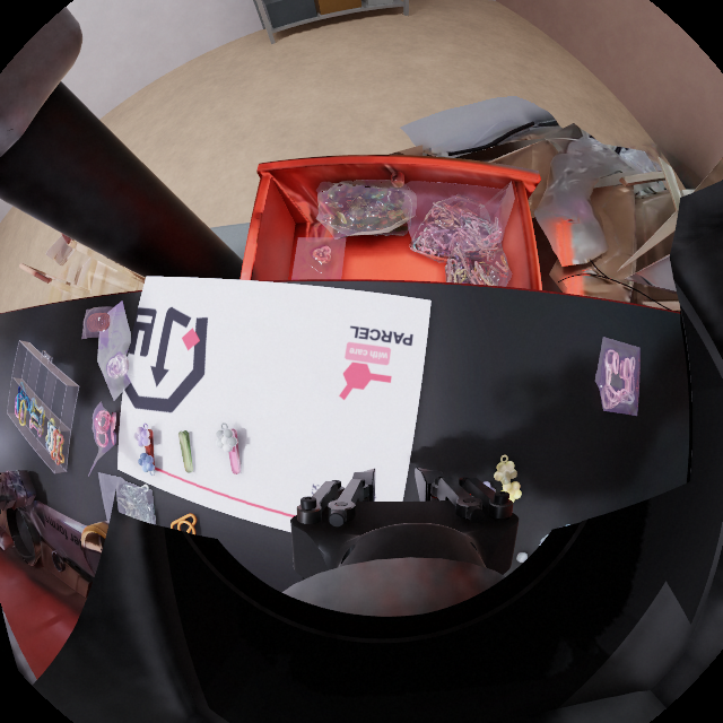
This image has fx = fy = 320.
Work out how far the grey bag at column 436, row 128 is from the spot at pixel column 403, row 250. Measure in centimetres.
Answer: 56.7
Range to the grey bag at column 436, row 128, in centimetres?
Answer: 72.9
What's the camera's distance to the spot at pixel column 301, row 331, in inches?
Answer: 11.5
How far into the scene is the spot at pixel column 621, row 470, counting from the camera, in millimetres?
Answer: 252
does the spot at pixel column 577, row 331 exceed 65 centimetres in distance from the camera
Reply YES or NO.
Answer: NO
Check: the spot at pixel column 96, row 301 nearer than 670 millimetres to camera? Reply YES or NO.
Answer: YES
